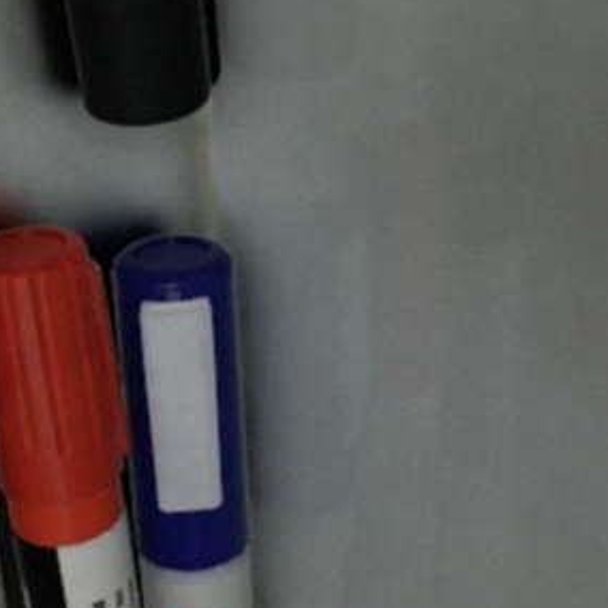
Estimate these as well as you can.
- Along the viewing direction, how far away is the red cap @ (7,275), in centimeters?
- Approx. 15.7 cm
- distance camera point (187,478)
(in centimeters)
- Approx. 18.0 cm
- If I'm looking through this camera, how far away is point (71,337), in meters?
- Approx. 0.163 m
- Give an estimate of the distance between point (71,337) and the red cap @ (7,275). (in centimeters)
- Approx. 1.1 cm
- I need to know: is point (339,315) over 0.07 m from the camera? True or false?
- True
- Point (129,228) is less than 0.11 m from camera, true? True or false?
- False
